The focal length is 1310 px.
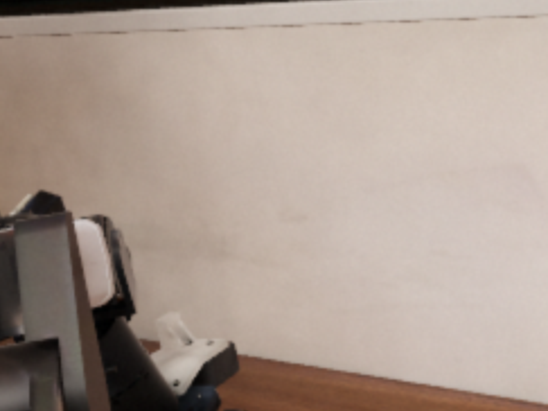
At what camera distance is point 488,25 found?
43.47 inches

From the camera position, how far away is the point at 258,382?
137.2 centimetres

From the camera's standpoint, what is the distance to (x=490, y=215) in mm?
1165

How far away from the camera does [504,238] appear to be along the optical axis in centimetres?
116.3

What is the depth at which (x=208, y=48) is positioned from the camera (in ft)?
4.393

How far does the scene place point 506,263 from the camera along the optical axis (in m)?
1.170

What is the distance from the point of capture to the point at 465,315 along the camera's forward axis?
4.007 feet

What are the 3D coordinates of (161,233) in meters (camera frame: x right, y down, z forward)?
(-0.123, 0.032, 1.482)

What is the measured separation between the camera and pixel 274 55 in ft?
4.205

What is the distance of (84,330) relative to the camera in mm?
658
